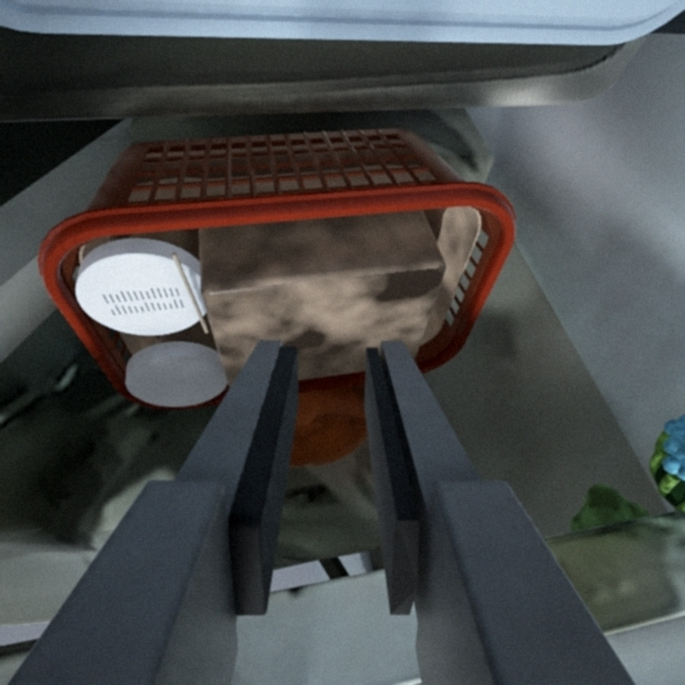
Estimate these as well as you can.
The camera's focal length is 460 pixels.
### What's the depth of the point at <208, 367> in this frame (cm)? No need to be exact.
Around 24 centimeters.

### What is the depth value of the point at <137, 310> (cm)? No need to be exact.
It's about 20 centimeters away.

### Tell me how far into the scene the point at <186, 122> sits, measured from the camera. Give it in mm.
Roughly 254 millimeters from the viewpoint.

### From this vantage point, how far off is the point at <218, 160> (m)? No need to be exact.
Approximately 0.22 meters.

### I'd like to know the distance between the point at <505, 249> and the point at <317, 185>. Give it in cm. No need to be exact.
roughly 9 centimeters

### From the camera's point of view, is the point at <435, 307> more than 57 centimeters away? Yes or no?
no

